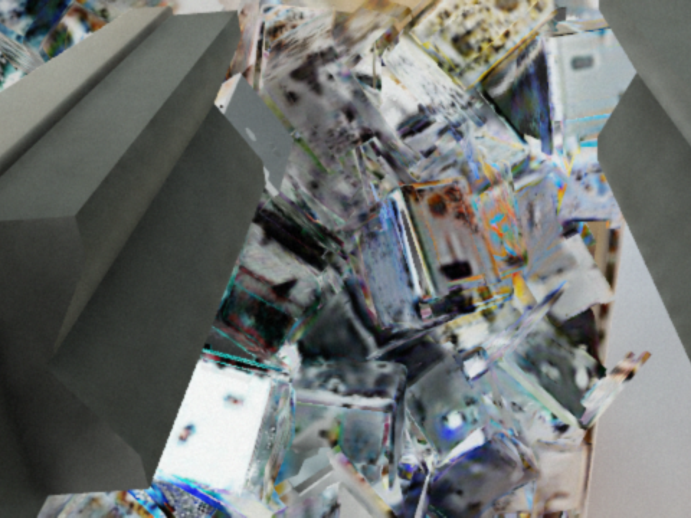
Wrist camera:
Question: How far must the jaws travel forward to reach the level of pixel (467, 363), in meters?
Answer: Still 0.164 meters.

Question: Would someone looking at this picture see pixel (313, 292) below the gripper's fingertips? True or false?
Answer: True.

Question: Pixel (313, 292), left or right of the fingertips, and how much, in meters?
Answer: Roughly 0.037 meters left.

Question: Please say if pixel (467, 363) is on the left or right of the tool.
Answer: Looks like right.

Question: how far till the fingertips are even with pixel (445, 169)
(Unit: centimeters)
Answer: Close to 15.2 centimeters.

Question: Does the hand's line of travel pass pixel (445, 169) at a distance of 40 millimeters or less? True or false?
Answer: False.

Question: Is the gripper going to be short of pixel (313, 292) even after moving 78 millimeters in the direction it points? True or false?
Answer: True.

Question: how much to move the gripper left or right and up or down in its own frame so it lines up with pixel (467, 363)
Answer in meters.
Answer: Move the gripper 0.014 meters right and 0.148 meters down.

